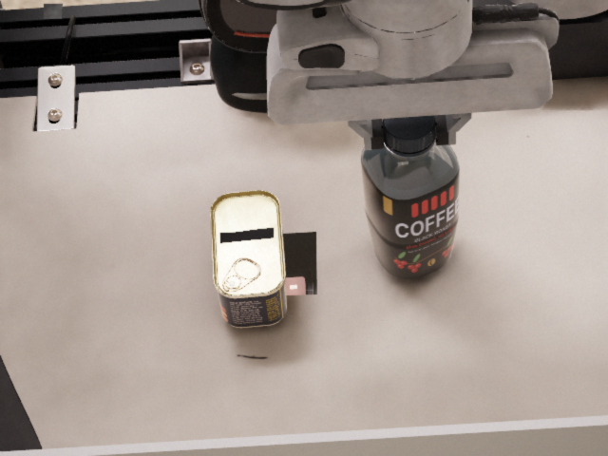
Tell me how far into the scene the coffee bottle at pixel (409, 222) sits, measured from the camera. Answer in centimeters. The coffee bottle at pixel (409, 222) has a depth from the camera of 135 cm.
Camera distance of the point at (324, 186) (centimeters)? The point at (324, 186) is at a depth of 148 cm.
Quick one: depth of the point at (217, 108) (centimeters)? As far as I can tell, the point at (217, 108) is 154 cm from the camera.
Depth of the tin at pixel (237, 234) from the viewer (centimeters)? From where the picture was taken, the tin at pixel (237, 234) is about 140 cm away.
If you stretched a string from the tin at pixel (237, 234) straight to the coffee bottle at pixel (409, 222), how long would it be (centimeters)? In the real scene, the tin at pixel (237, 234) and the coffee bottle at pixel (409, 222) are separated by 14 cm, point to point.
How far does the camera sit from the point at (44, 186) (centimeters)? From the lens, the point at (44, 186) is about 150 cm away.
